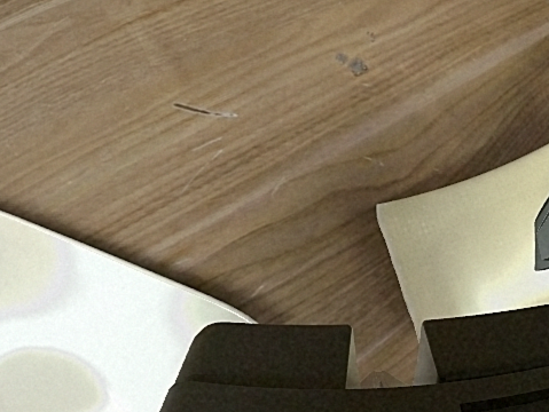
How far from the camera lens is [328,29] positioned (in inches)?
10.75

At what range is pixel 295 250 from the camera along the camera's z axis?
9.27 inches

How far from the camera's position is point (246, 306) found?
0.22m

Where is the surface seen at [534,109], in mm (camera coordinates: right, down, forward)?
(207, -72, 291)

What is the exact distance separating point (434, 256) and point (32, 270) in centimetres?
19.0

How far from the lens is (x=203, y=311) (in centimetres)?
19.9

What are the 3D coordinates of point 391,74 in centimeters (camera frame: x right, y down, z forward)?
(7.9, -8.9, 27.3)

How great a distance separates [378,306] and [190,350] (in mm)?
200

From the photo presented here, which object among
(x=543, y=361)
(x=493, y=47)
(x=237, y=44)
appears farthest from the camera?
(x=493, y=47)

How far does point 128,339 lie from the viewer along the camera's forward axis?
0.656 ft

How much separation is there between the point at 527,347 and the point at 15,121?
26.4cm

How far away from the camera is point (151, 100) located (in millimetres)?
241

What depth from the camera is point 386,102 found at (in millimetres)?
267

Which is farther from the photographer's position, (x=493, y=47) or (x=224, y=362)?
(x=493, y=47)

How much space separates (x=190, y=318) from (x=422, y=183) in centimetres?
16.0

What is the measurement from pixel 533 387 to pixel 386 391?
0.01 metres

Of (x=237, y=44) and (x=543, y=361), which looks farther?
(x=237, y=44)

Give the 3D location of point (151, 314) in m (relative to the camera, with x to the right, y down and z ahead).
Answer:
(-0.060, 0.054, 0.201)

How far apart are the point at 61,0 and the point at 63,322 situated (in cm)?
19.8

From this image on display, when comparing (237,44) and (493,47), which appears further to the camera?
(493,47)

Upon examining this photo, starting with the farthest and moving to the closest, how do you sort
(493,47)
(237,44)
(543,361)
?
(493,47)
(237,44)
(543,361)

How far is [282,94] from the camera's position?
0.839 feet

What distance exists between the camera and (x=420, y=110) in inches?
10.65
